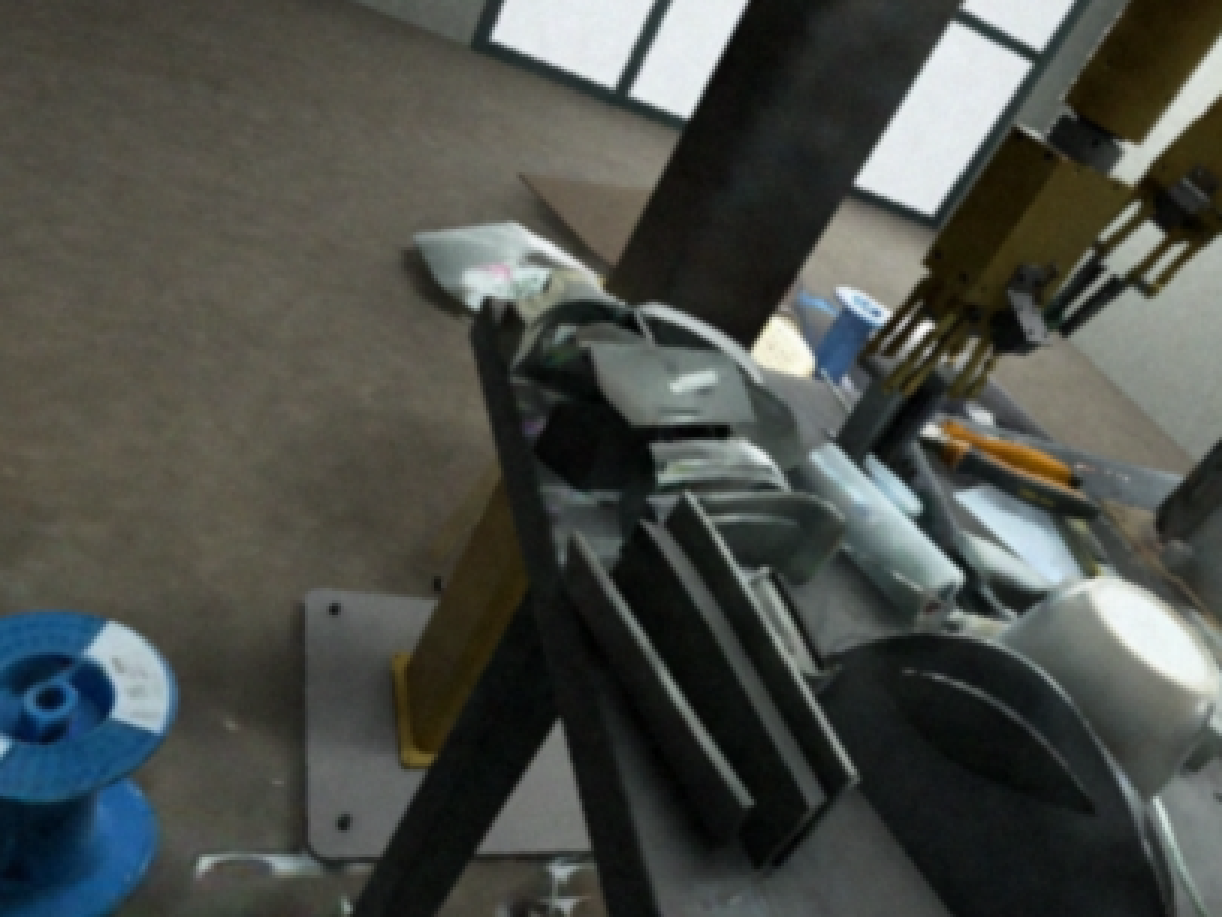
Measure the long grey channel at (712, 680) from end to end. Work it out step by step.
True span ≈ 14.6 cm
Edges: (628, 537), (805, 838)
Span in pixels = √((805 − 628)² + (838 − 537)²) = 349 px
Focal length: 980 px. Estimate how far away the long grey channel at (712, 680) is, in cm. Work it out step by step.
Depth = focal length × true span ÷ span in pixels = 980 × 14.6 ÷ 349 = 41.0 cm
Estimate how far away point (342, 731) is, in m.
1.358
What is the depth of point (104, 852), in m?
1.117
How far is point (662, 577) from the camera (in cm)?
42.8
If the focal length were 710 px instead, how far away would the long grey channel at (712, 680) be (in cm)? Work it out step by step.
Depth = focal length × true span ÷ span in pixels = 710 × 14.6 ÷ 349 = 29.7 cm
